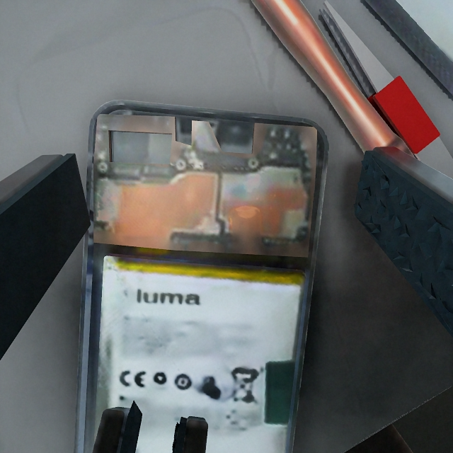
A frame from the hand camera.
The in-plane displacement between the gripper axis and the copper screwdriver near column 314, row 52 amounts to 2.7 cm right and 3.1 cm up.
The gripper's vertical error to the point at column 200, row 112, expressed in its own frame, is 1.5 cm up.
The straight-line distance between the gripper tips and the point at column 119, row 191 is 3.4 cm.
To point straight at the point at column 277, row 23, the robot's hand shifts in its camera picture up.
